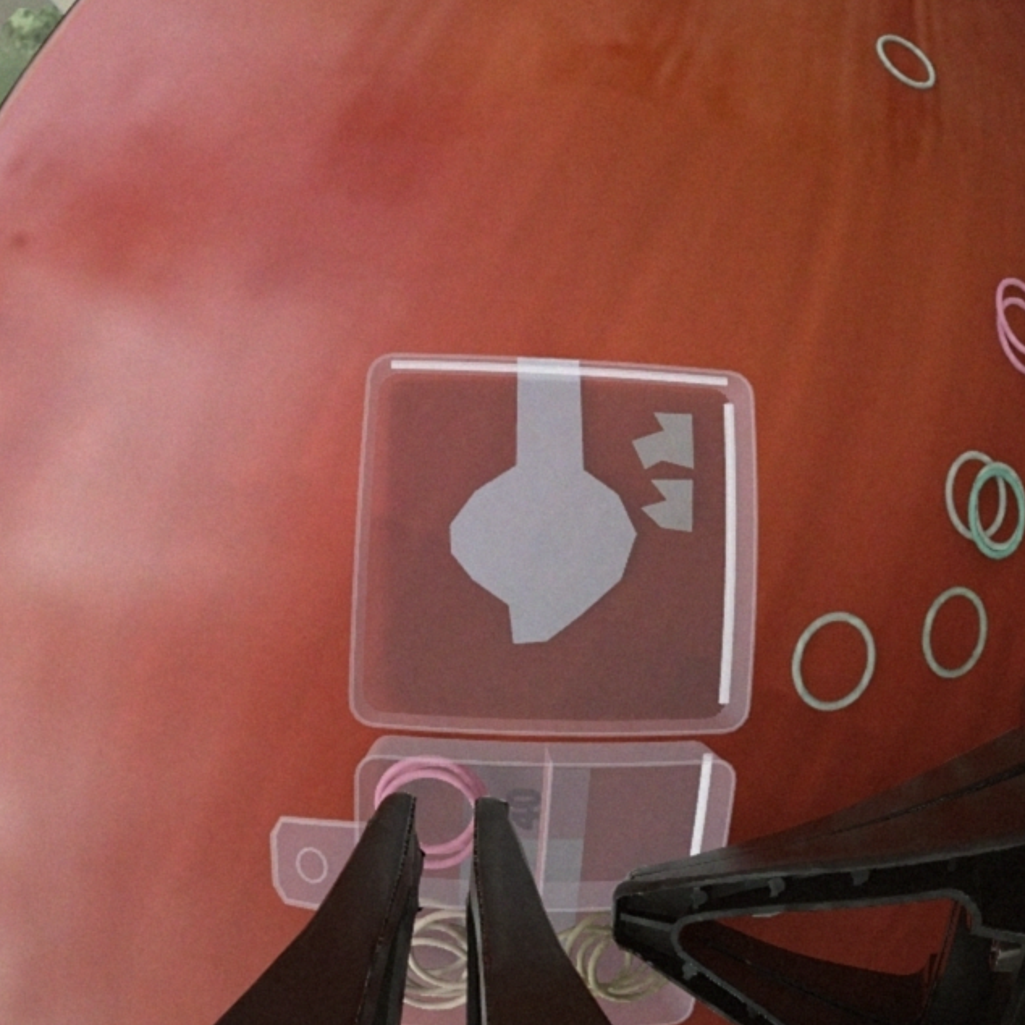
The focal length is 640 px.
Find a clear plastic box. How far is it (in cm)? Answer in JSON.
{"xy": [576, 586], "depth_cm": 11.5}
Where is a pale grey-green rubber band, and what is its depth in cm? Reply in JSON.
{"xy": [836, 615], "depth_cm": 11.4}
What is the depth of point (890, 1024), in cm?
6.5
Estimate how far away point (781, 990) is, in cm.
7.6
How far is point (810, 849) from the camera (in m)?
0.076
